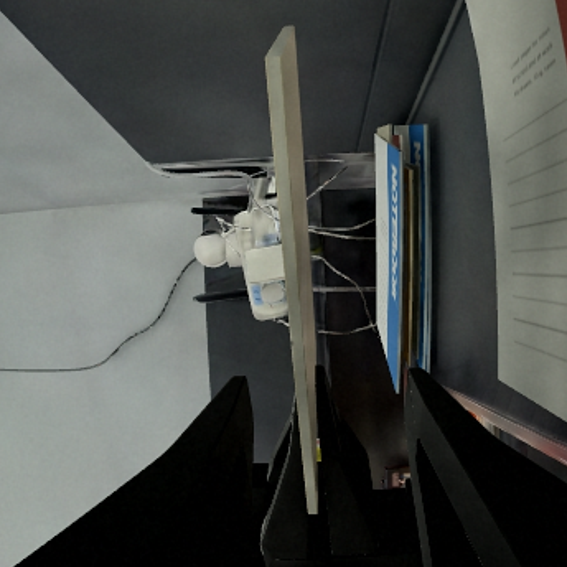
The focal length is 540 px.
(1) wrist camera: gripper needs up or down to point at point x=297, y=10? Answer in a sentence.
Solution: For the jaws to point directly at point x=297, y=10, the camera frame direction is up.
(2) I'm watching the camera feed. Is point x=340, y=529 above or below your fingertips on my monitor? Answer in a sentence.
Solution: In the camera image, point x=340, y=529 is below the fingertips.
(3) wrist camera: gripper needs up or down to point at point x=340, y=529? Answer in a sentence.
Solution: For the jaws to point directly at point x=340, y=529, the camera frame direction is down.
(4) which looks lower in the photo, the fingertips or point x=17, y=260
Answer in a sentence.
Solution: The fingertips are lower in the photo.
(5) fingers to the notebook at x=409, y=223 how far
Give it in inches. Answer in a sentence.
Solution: The straight-line distance between the gripper tips and the notebook at x=409, y=223 is 15.9 inches.
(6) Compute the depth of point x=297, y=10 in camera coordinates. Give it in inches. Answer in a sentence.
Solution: Along the camera's viewing axis, point x=297, y=10 is 15.5 inches out.
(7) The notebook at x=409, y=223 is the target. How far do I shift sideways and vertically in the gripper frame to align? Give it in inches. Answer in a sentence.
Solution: The sideways and vertical offset from the gripper's axis to the notebook at x=409, y=223 is 3.7 inches right and 5.5 inches down.
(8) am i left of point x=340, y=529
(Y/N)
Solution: Y
